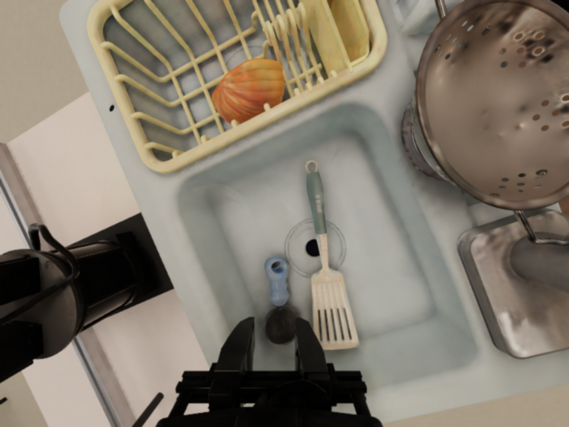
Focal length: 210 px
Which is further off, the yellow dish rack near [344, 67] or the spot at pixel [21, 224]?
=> the spot at pixel [21, 224]
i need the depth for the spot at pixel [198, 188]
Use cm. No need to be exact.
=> approximately 18 cm
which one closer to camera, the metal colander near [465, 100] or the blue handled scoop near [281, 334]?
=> the metal colander
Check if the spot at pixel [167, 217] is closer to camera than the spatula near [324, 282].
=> yes
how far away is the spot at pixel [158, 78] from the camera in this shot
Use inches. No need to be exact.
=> approximately 8 in
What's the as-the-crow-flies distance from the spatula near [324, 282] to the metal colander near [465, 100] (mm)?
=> approximately 176 mm
